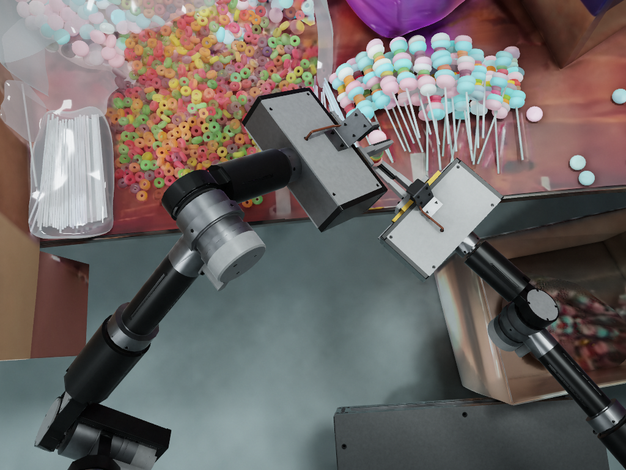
Determine the distance from the candy skewer at (397, 43) to pixel (214, 122). I need it in cm.
=> About 31.8 centimetres.
How much more depth does pixel (463, 428) have than the candy skewer at (397, 43) (cm)?
=> My estimate is 21.4 centimetres.
Tell me how far it is between pixel (412, 431) and pixel (53, 345). I need it in cm.
=> My estimate is 67.7 centimetres.
